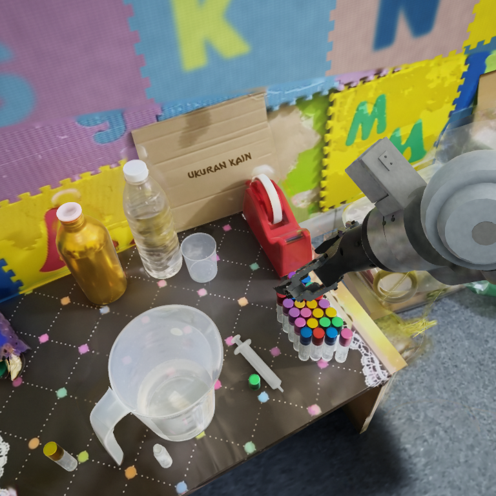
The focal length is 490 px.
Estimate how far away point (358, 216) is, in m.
1.026
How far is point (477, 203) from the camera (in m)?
0.350
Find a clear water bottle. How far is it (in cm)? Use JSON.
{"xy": [144, 201], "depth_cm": 67.6}
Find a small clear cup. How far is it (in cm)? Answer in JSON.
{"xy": [203, 264], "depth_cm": 76.6}
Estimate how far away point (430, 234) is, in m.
0.392
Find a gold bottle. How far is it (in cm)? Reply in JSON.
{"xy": [84, 261], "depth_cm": 69.1}
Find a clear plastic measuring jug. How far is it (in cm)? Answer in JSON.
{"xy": [178, 347], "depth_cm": 65.9}
